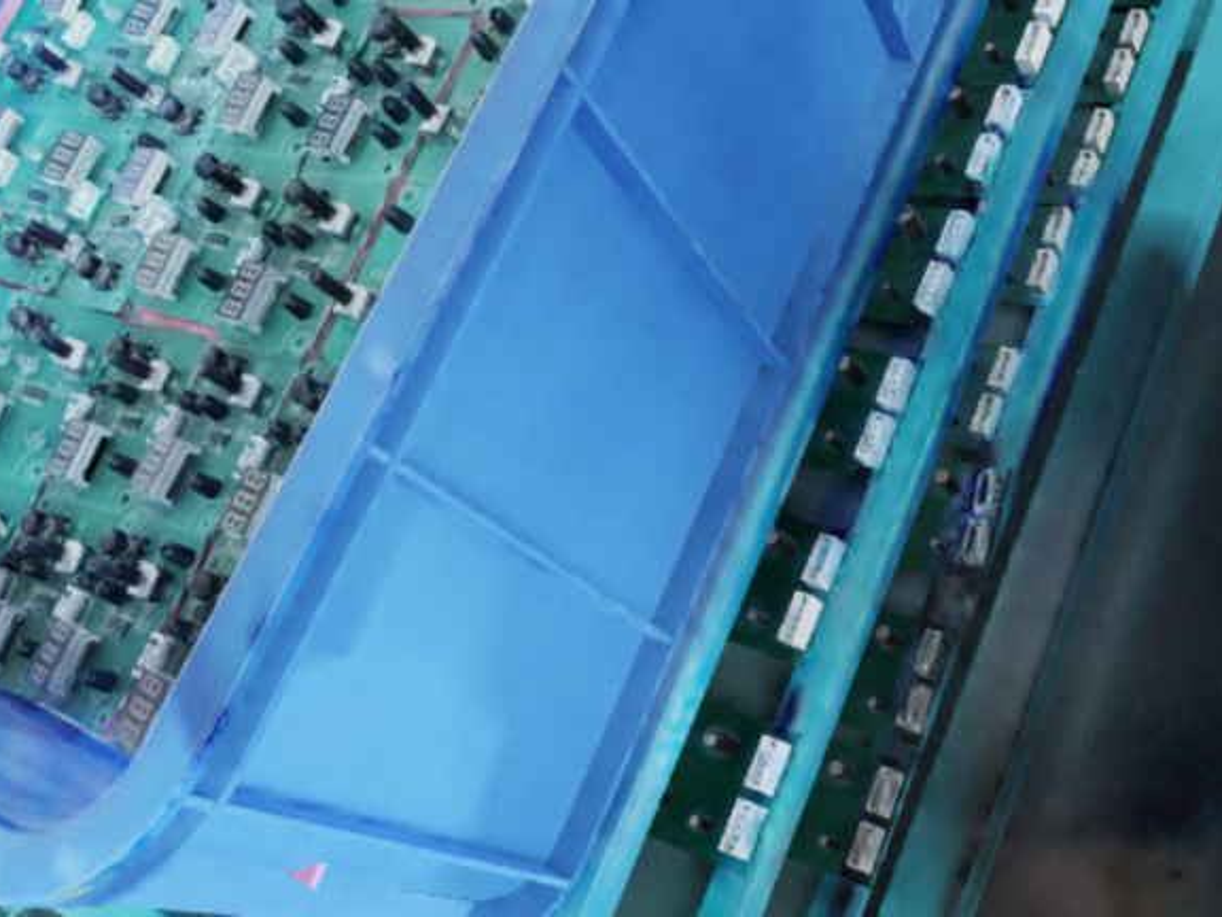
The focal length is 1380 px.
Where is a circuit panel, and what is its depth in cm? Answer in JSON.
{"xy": [266, 272], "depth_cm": 48.2}
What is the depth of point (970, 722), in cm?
86.9
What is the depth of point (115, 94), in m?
0.57
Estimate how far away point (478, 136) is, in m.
0.35
